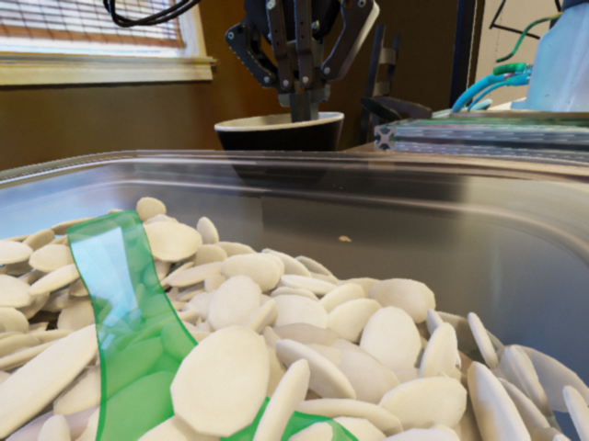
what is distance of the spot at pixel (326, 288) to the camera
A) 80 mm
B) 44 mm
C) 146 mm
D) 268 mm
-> A) 80 mm
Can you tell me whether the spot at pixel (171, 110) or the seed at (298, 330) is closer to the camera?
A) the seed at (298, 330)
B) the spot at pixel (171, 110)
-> A) the seed at (298, 330)
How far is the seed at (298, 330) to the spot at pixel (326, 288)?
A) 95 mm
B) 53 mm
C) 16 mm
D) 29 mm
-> C) 16 mm
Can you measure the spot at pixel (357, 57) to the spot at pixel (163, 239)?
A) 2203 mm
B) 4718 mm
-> A) 2203 mm
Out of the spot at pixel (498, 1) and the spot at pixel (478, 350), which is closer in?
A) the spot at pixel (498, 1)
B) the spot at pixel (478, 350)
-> B) the spot at pixel (478, 350)
